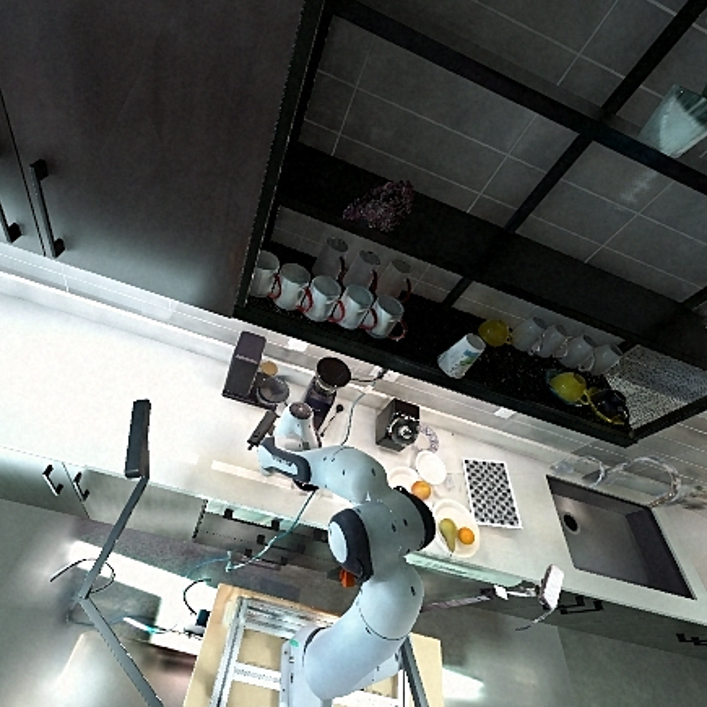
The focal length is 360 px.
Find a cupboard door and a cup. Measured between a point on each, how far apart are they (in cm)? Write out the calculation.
Cupboard door: at (31, 470), depth ≈ 133.9 cm
Cup: at (467, 348), depth ≈ 98.2 cm
Difference in the image plane ≈ 151.8 cm
Depth difference = 133.9 - 98.2 = 35.7 cm
Distance = √(difference in the image plane² + depth difference²) = √(151.8² + 35.7²) = 155.9 cm
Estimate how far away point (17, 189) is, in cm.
78.5
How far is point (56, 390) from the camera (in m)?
1.322
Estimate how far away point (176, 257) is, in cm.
86.3
